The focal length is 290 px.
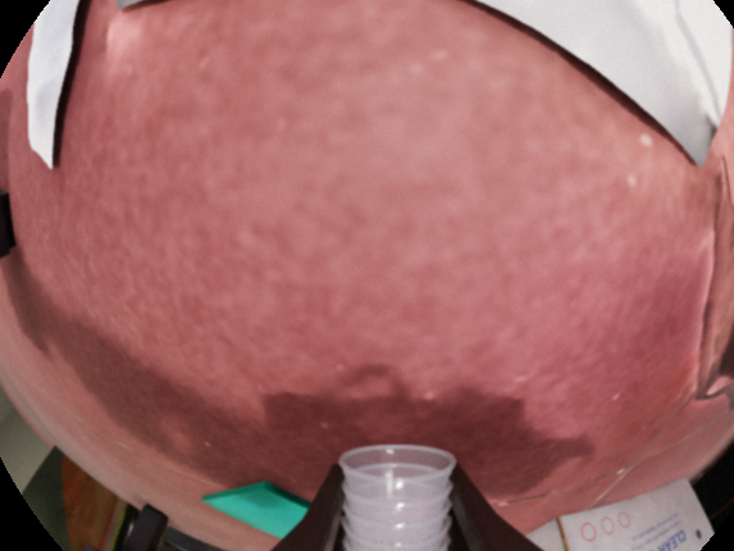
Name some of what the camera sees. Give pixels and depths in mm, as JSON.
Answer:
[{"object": "teal board", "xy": [283, 517], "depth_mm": 164}, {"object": "clear cup", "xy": [364, 477], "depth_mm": 72}]

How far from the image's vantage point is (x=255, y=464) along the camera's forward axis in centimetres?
13.7

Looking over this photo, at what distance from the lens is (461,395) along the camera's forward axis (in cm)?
9.6

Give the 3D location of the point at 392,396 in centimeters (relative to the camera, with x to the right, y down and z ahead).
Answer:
(0.9, 4.3, 9.9)

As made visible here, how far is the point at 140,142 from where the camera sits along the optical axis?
0.068 metres

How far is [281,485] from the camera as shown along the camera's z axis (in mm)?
146

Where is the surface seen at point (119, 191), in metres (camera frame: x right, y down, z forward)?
(-0.089, -0.029, 0.076)

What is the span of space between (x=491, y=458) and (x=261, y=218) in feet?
0.468

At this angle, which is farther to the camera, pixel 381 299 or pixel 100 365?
pixel 100 365

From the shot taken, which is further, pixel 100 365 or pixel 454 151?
pixel 100 365

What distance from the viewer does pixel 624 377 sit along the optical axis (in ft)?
0.294

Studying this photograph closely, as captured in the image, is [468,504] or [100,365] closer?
[468,504]

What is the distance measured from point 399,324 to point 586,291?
0.202ft

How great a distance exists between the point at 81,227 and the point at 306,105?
114mm

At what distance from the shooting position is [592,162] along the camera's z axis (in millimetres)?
59

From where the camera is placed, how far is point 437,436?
0.355ft

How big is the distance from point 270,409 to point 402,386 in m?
0.057

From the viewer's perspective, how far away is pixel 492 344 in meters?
0.086
